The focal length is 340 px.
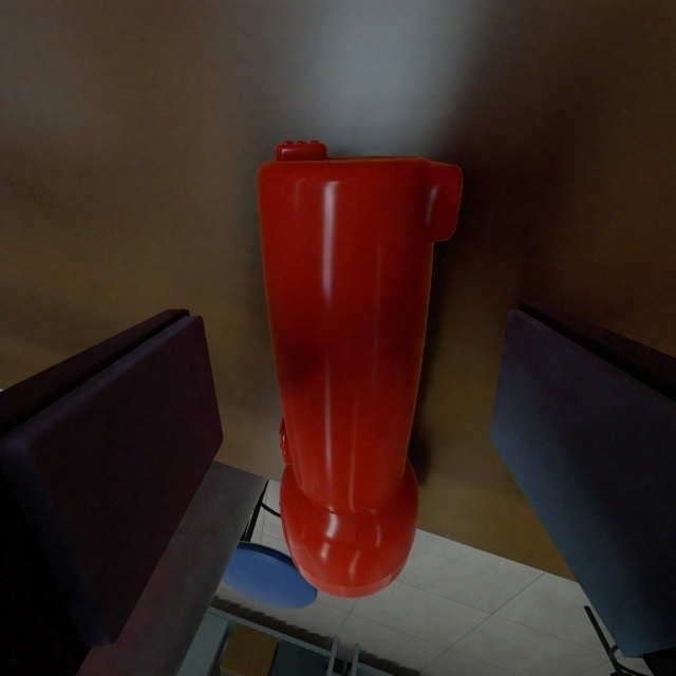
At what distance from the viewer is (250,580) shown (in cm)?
98.2

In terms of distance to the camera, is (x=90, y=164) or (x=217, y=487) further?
(x=217, y=487)

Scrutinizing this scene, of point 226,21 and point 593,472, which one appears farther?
point 226,21

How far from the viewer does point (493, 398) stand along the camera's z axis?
0.107m

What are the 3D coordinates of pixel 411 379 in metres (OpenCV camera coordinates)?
(0.016, 0.009, 0.075)

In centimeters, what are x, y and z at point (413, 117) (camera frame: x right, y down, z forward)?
(1.6, -4.7, 7.3)

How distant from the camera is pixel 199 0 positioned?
71 mm

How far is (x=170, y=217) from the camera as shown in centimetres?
9.9

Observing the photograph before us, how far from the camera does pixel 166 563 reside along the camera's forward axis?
0.684ft

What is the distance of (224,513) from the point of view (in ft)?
0.835

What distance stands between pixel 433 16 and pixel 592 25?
0.090 feet

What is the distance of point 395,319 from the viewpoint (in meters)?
0.063

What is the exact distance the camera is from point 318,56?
0.234 ft

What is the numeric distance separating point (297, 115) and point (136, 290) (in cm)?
7.9

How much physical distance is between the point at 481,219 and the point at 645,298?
44 mm

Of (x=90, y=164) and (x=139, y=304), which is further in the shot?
(x=139, y=304)

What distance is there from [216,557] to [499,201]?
0.277 meters
